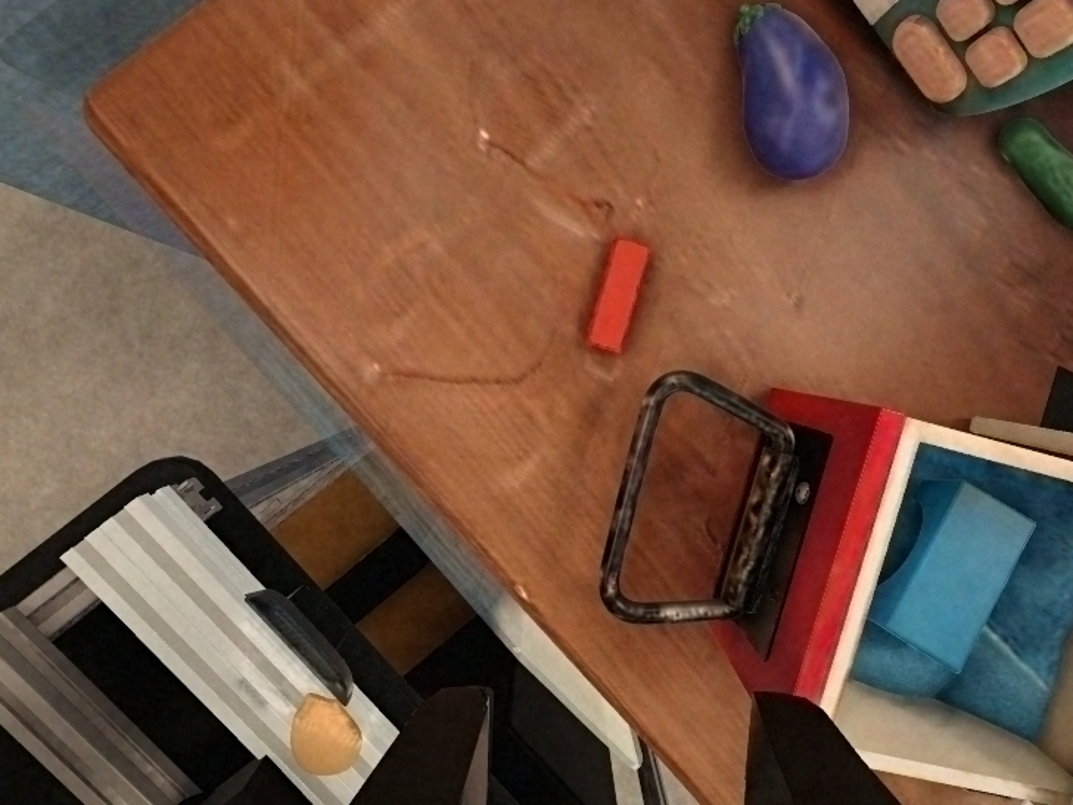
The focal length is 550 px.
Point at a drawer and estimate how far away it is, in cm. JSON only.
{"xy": [801, 462], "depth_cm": 20.7}
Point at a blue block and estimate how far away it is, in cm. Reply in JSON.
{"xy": [963, 531], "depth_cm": 19.3}
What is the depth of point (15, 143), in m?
0.245
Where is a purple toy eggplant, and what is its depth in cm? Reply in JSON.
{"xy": [780, 46], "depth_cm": 21.6}
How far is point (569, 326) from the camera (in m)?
0.245
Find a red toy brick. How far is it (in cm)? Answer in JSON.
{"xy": [613, 305], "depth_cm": 23.5}
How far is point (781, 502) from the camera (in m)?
0.207
